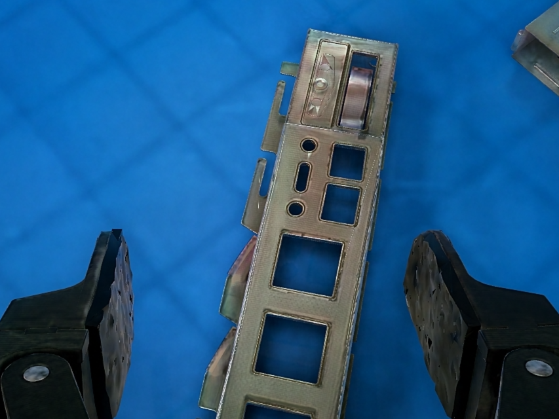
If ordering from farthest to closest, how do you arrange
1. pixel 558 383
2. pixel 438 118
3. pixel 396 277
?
pixel 438 118 > pixel 396 277 > pixel 558 383

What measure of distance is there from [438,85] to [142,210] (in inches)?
3.70

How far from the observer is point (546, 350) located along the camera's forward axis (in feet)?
0.402

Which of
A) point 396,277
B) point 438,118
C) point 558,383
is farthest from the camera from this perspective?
point 438,118

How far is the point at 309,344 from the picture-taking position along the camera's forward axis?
199mm

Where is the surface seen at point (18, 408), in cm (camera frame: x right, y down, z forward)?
(-3.5, 2.7, 10.6)

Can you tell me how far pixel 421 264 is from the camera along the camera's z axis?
15.8cm

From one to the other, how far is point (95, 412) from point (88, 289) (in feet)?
0.067

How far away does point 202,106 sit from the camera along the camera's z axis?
22.9 cm

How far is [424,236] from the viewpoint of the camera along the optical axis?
15.9 centimetres

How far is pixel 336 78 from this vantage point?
21.5 centimetres

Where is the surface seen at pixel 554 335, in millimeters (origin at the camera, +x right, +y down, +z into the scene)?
(43, 20, 125)

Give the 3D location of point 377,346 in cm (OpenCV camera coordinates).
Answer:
(2.4, 3.4, 20.0)

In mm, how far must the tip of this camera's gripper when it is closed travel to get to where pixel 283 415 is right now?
47

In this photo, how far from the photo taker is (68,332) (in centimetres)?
12.3

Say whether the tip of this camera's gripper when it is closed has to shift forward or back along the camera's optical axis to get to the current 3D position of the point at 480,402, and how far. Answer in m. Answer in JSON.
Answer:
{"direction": "back", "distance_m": 0.042}

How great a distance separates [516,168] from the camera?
0.734ft

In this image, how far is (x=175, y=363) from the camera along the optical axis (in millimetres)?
196

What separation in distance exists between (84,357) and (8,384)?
0.047 feet

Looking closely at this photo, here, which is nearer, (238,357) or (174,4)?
(238,357)

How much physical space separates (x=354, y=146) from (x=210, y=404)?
0.239 feet

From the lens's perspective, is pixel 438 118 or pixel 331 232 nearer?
pixel 331 232

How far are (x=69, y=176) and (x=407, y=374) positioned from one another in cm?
10.5

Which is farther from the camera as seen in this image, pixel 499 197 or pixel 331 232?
pixel 499 197

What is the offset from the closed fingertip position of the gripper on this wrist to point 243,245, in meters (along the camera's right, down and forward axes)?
(-0.008, 0.000, 0.043)

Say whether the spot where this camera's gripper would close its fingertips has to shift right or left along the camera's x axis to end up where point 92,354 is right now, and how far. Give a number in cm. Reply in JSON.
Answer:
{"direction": "left", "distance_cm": 2.8}

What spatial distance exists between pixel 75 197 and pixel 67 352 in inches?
4.04
